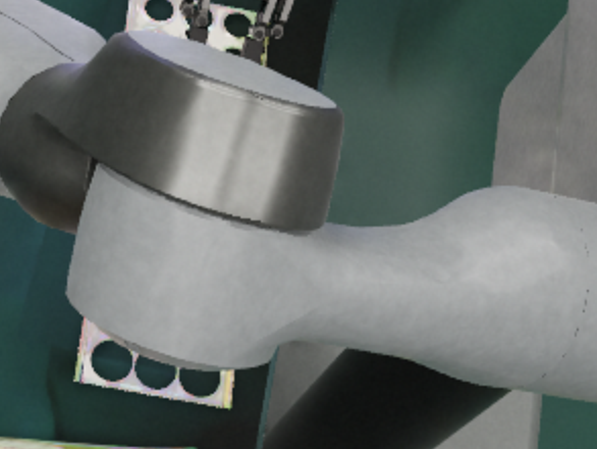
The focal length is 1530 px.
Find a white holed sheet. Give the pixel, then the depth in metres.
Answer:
(88, 329), 1.155 metres

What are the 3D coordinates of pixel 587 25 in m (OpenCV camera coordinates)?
(0.173, -0.120, 0.950)

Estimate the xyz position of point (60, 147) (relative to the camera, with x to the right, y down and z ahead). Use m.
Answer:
(-0.099, -0.032, 0.628)

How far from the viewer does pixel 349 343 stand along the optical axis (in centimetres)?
60.6

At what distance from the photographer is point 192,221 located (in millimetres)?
552

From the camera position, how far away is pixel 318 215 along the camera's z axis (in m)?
0.580

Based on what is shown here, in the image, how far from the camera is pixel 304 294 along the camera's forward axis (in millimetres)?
577

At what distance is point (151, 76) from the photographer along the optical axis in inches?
22.18

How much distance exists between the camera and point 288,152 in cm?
55.7

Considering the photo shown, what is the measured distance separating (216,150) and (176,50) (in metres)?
0.054

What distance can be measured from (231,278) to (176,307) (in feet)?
0.075

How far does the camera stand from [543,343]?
0.644 meters

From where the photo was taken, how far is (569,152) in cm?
92.3
